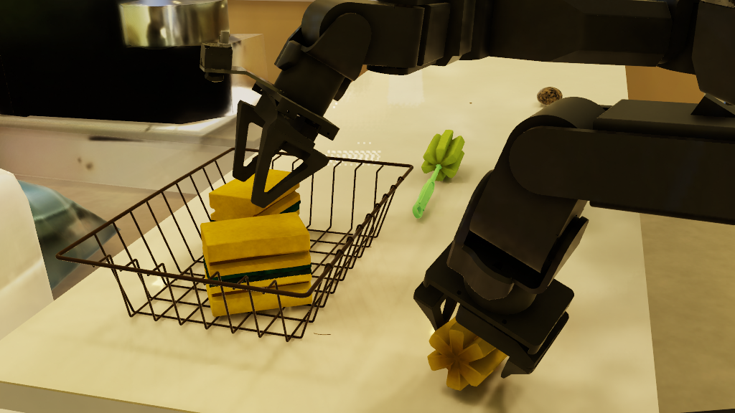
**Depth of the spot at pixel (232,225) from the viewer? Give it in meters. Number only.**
0.798

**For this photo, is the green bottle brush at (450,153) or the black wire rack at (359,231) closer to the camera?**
black wire rack

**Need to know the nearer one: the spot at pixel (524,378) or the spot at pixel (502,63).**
spot at pixel (524,378)

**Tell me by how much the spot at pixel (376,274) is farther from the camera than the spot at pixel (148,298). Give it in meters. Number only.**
0.119

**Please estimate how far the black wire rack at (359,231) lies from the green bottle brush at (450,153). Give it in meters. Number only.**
0.407

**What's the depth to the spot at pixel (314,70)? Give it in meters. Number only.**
0.732

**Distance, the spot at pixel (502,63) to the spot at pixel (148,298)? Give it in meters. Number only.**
1.491

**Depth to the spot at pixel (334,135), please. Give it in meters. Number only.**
0.735

